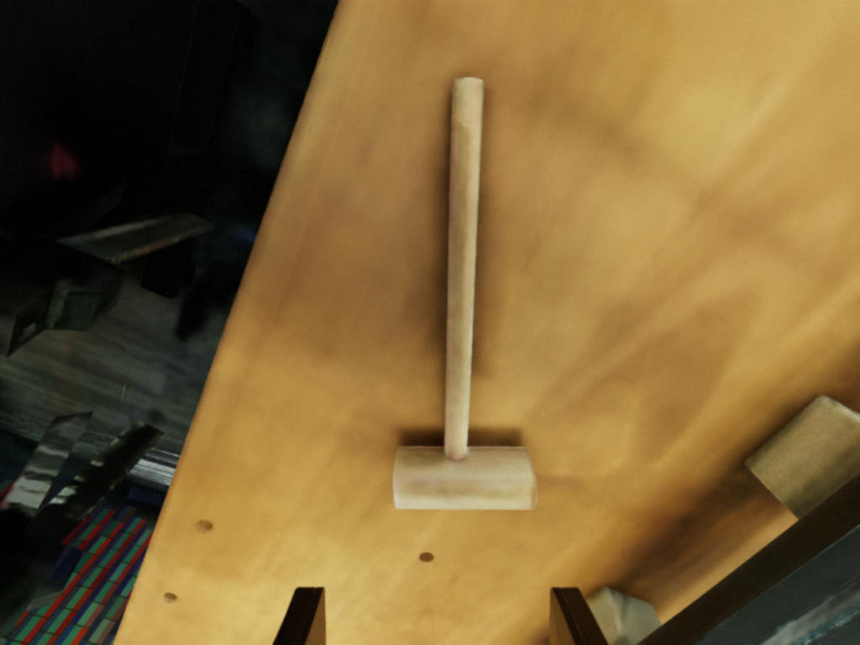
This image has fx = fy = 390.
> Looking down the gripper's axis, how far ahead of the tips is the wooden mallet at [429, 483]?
roughly 2.7 in
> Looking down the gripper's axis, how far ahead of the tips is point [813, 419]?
roughly 3.1 in
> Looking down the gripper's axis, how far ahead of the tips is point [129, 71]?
roughly 6.5 in
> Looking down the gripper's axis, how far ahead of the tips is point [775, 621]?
roughly 2.3 in
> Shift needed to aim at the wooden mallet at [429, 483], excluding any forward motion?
left 0.1 in / up 0.0 in
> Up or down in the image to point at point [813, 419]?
up
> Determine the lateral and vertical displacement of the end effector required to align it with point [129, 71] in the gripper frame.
left 7.7 in / up 8.9 in
